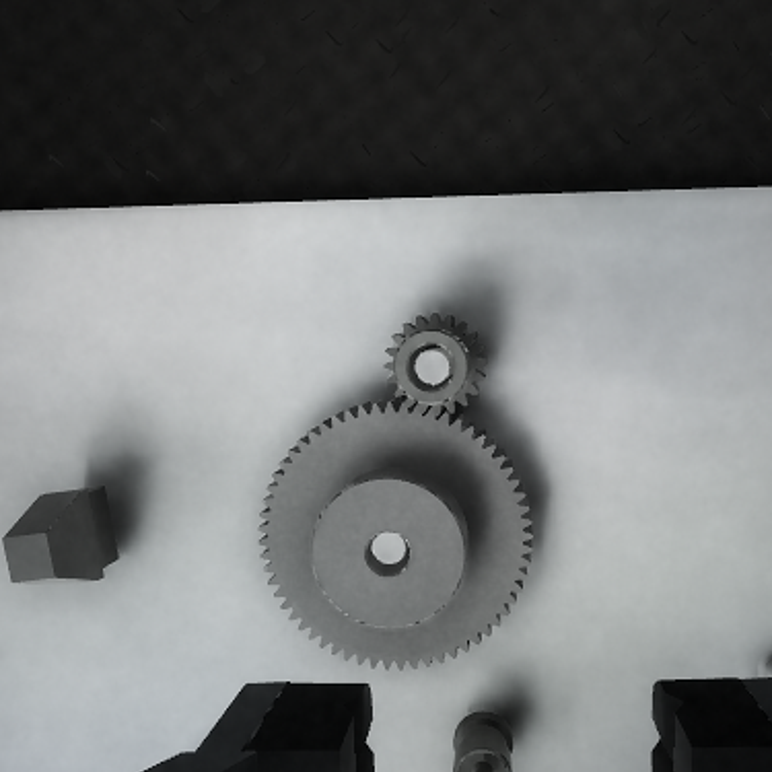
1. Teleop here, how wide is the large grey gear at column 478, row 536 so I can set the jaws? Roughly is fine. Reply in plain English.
Looks like 6cm.
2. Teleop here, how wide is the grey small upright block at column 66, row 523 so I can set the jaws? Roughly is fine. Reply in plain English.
Looks like 3cm.
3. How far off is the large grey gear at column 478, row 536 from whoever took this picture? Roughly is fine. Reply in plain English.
Looks like 16cm.
